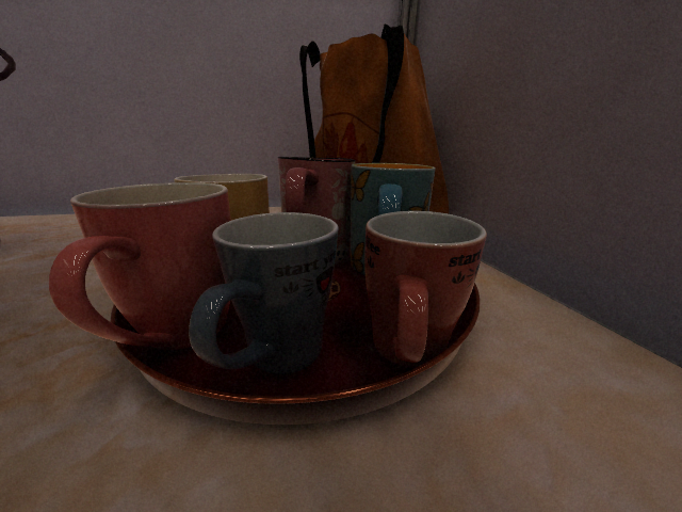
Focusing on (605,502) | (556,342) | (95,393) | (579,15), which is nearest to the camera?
(605,502)

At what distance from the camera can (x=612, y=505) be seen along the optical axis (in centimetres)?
11.3

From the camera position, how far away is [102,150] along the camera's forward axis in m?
0.559

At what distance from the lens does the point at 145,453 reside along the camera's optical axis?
0.422ft

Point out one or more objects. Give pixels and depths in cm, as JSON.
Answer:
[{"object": "small pink cup", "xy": [437, 255], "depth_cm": 13.4}, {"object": "large pink cup", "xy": [162, 234], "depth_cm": 14.7}, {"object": "blue-grey cup", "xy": [295, 296], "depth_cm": 14.1}]

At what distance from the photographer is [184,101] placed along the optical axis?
22.18 inches

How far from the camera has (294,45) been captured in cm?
57.6

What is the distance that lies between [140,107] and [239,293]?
637 millimetres

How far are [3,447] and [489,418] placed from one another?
0.793 feet

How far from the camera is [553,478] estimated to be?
122mm

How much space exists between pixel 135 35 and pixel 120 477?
69.8 centimetres

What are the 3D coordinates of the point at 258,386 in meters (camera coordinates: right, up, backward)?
(-0.049, -0.077, -0.162)

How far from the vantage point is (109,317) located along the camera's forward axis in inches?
8.99

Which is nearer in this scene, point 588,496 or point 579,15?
point 588,496

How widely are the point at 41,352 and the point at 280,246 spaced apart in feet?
0.664

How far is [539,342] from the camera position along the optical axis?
0.680 feet

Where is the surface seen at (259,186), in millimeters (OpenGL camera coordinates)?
(-75, 64, -251)

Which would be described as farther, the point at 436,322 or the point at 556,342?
the point at 556,342
